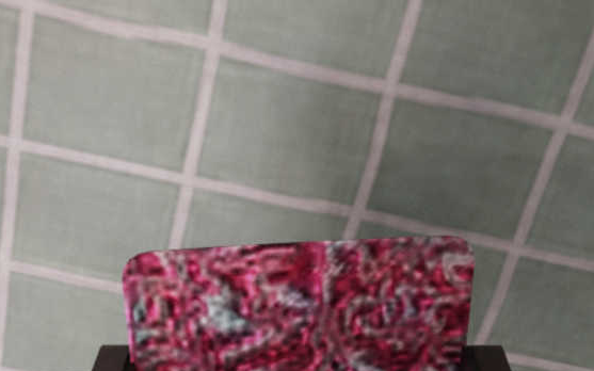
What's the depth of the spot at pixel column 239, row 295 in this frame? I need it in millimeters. Approximately 140 mm.
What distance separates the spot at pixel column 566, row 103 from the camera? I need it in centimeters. 22.5 cm from the camera.
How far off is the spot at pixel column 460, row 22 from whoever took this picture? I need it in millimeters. 217 mm.
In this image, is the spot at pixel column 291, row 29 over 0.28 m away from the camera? nope
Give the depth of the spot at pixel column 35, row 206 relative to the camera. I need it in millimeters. 240 mm, roughly.
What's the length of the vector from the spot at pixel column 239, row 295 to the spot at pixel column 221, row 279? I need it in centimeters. About 0.4 cm apart.
